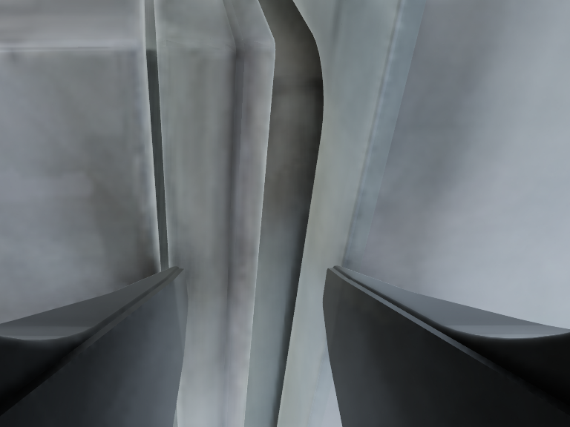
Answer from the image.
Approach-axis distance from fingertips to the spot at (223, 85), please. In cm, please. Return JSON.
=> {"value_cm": 1}
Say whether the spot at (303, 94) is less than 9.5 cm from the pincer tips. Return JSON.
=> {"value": true}
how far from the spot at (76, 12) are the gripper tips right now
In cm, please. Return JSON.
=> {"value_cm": 6}
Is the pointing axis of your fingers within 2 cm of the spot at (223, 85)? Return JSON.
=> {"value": false}
